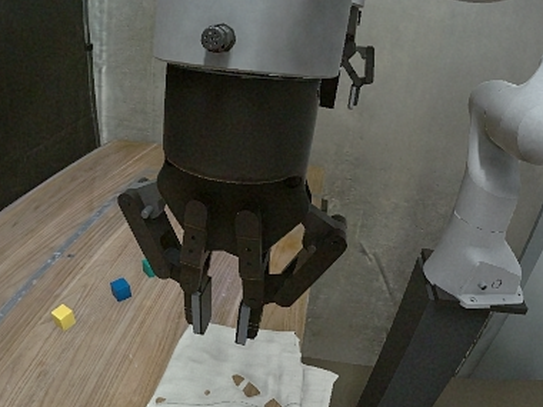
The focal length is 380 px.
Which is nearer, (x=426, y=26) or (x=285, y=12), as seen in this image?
(x=285, y=12)

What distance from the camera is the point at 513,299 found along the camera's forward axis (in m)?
0.612

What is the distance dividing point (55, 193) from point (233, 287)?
56.3cm

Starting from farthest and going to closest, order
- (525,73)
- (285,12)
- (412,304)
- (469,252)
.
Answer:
(525,73) → (412,304) → (469,252) → (285,12)

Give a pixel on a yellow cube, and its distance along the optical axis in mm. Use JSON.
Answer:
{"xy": [63, 313], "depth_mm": 475}

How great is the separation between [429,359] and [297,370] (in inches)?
15.71

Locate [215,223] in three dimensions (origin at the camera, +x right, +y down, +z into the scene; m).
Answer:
(-0.030, 0.011, 0.199)

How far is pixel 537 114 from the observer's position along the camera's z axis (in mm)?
417

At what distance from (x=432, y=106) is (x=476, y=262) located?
1.958ft

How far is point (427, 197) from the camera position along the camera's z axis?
1140mm

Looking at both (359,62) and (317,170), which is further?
(317,170)

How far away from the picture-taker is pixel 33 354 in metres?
0.425

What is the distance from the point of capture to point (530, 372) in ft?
4.549

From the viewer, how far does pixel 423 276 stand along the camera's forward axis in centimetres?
69.2

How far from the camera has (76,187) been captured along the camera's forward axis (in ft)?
2.896

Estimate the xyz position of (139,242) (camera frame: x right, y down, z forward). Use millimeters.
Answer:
(-79, 22, 213)

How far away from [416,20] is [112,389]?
109.4cm

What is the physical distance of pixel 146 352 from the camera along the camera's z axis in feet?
1.538
